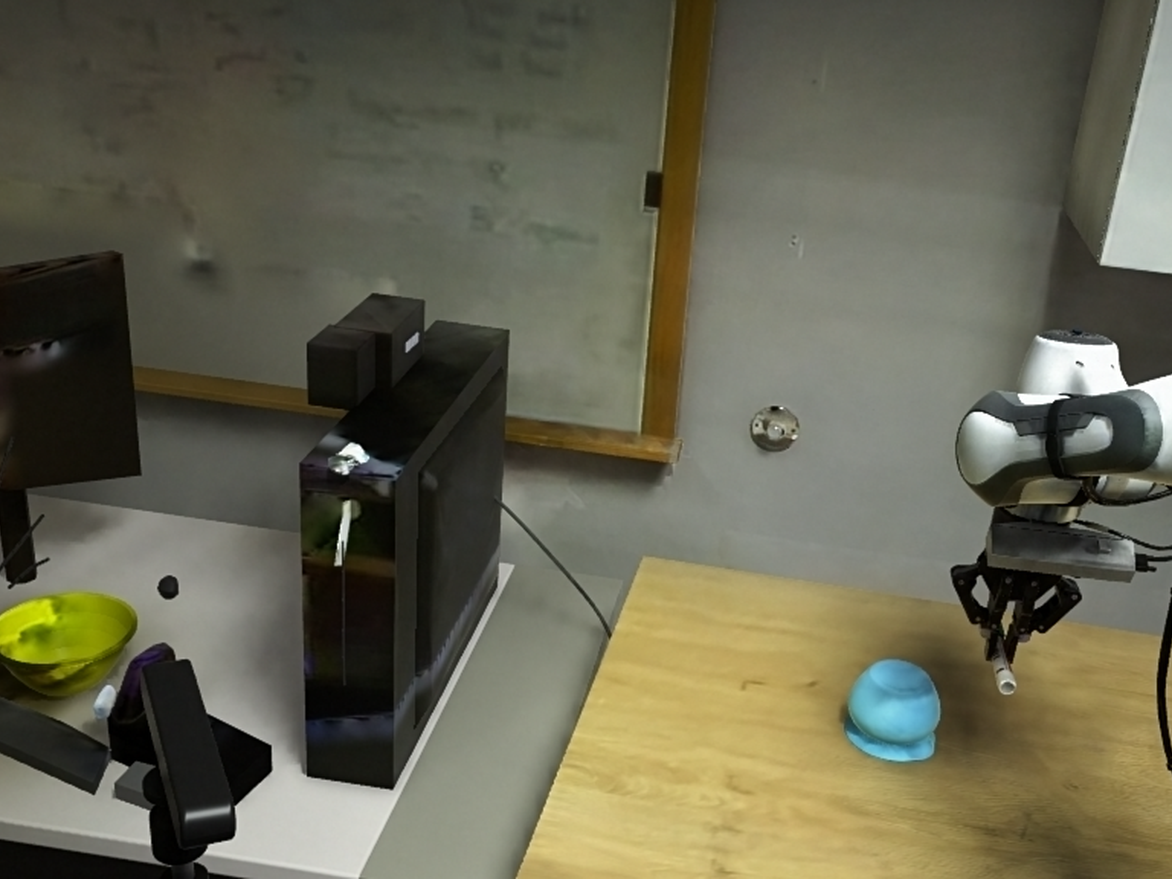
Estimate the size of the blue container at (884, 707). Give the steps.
Real span: about 10.9 cm
Edge pixels: (884, 759), (902, 660)
Span in the image = sqrt((902 - 884)^2 + (759 - 660)^2) = 101 px
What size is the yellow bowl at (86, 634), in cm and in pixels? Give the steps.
Real span: about 15.6 cm
Edge pixels: (20, 680), (100, 593)
Span in the image = sqrt((100 - 20)^2 + (680 - 593)^2) = 118 px
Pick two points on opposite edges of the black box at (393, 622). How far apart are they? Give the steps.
Real span: about 49.3 cm
Edge pixels: (386, 788), (405, 372)
Span in the image = sqrt((405 - 386)^2 + (788 - 372)^2) = 416 px
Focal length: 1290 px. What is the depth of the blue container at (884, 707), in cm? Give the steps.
Distance from the camera = focal length * real span / span in the image = 1290 * 10.9 / 101 = 139.2 cm
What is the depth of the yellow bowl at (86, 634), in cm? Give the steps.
Distance from the camera = focal length * real span / span in the image = 1290 * 15.6 / 118 = 170.5 cm
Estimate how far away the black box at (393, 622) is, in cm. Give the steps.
Distance from the camera = focal length * real span / span in the image = 1290 * 49.3 / 416 = 152.9 cm
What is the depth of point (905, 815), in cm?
130.5
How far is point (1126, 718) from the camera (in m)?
1.504
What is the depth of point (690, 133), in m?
1.832
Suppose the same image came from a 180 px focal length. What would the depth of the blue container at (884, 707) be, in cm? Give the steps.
Distance from the camera = focal length * real span / span in the image = 180 * 10.9 / 101 = 19.4 cm
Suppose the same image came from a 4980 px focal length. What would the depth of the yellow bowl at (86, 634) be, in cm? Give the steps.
Distance from the camera = focal length * real span / span in the image = 4980 * 15.6 / 118 = 658.4 cm
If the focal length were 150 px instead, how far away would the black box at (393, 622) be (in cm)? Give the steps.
Distance from the camera = focal length * real span / span in the image = 150 * 49.3 / 416 = 17.8 cm
